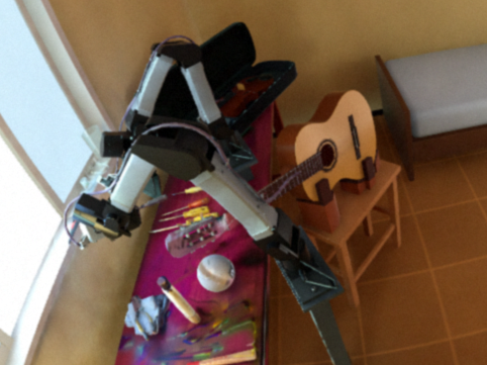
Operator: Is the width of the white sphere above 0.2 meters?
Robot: no
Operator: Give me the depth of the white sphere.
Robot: about 0.984 meters
